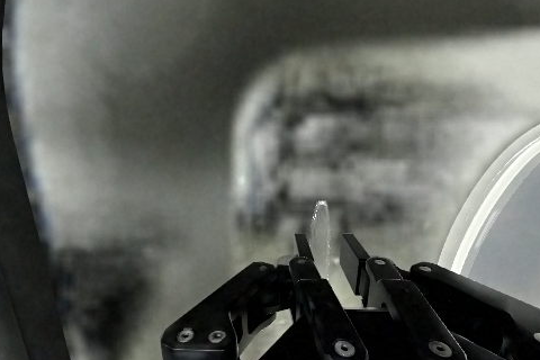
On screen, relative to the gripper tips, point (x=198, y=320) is lower.
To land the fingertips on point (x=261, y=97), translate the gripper 3.9 centimeters left, 9.0 centimeters up and 0.9 centimeters forward.
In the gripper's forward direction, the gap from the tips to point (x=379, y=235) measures 0.8 centimeters.
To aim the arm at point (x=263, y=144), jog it 3.8 centimeters left and 6.4 centimeters up.
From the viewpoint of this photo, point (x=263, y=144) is 16.6 centimeters away.
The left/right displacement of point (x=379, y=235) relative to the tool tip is 3.9 centimeters right.
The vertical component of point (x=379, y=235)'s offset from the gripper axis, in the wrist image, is 0.6 centimeters up.
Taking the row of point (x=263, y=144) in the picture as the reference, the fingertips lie below it.
